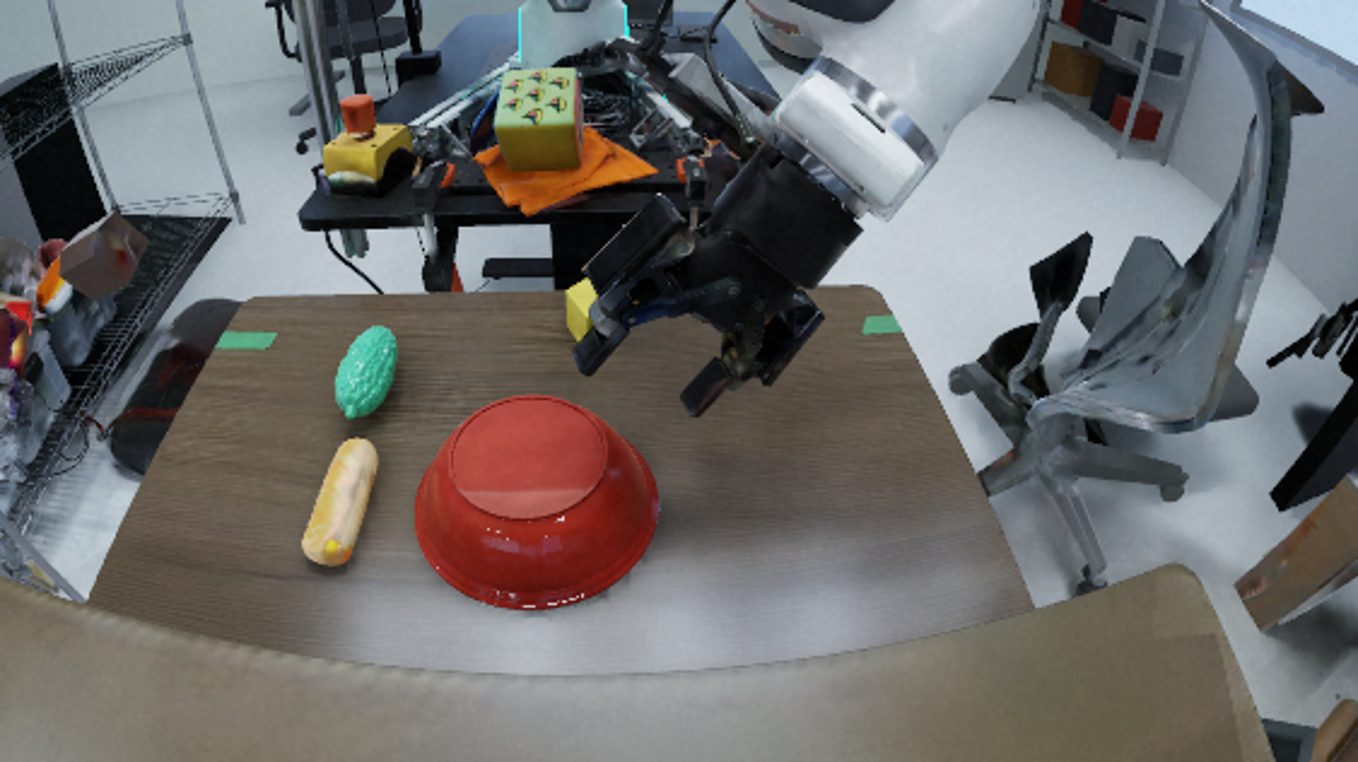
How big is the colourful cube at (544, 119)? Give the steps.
Actual size ≈ 10.8 cm
Edges: (475, 119), (583, 119)
Size in the image = 583 − 475 = 108 px
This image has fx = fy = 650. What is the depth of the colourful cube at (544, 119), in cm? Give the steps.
Distance from the camera = focal length × actual size ÷ size in the image = 650 × 10.8 ÷ 108 = 65.0 cm
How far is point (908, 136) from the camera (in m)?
0.29
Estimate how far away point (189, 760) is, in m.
0.15
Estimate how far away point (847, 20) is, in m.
0.29
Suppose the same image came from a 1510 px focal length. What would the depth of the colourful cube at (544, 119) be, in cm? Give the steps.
Distance from the camera = focal length × actual size ÷ size in the image = 1510 × 10.8 ÷ 108 = 151.0 cm
